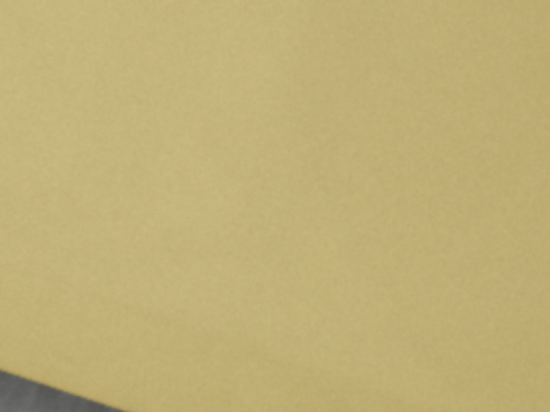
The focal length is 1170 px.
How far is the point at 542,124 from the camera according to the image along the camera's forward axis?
0.10m

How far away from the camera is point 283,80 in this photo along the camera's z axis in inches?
3.96

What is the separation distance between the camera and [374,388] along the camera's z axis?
110mm

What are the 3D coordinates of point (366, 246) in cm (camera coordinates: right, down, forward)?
(0.8, 0.4, 10.6)

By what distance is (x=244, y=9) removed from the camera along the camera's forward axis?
0.324 ft

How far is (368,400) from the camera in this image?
0.362ft

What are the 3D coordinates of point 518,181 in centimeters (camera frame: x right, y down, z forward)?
(2.1, -0.2, 10.5)

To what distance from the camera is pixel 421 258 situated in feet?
0.35

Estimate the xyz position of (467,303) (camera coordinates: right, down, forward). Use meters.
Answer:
(0.018, 0.009, 0.108)

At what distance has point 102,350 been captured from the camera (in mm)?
106

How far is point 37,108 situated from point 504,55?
0.04 meters

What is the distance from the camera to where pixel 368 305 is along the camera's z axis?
0.11 m

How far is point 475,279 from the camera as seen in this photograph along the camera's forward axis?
0.353 ft

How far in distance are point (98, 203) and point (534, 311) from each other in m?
0.04
